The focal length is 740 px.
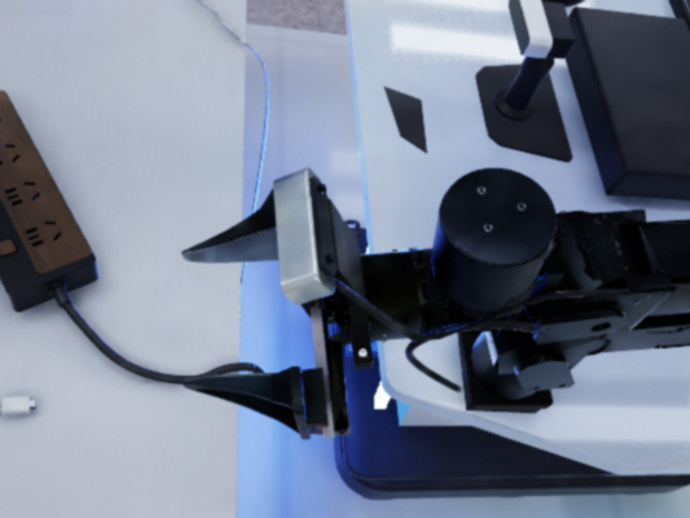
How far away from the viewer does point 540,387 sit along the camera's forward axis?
0.533 metres

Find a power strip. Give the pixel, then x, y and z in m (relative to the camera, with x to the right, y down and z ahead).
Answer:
(11,213), at (-0.259, -0.036, 0.573)

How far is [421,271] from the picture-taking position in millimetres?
450

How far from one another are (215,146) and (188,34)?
14.5 cm

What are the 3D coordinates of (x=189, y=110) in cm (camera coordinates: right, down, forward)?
(-14.7, -14.0, 69.8)

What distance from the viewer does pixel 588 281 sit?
44.4 cm

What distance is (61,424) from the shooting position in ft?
1.734

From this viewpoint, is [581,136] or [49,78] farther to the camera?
[581,136]

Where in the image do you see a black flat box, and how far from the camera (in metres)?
(624, 64), 0.793 metres

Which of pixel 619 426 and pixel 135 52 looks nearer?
pixel 619 426

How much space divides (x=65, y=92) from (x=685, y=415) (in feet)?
2.038

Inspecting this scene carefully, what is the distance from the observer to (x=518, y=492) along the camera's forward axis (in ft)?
4.162

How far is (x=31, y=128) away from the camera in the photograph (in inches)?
25.66

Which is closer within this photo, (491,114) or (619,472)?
(619,472)

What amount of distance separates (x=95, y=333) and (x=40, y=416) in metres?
0.069

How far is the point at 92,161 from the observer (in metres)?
0.647

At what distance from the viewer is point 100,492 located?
1.675 feet

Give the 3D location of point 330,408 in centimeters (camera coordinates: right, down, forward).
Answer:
(-0.8, 8.7, 43.2)

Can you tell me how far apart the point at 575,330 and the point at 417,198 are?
0.273m
